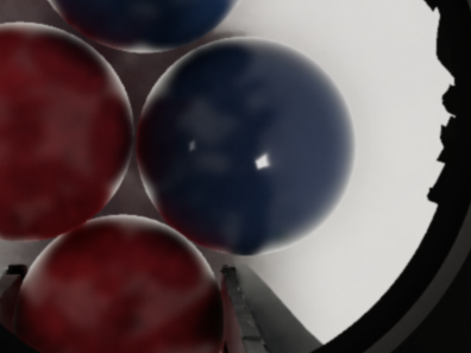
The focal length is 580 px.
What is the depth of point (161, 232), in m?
0.095
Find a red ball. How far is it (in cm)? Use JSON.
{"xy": [46, 136], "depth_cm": 7.9}
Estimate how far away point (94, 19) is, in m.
0.081
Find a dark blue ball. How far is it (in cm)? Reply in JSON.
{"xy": [251, 178], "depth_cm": 7.8}
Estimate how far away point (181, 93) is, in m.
0.084
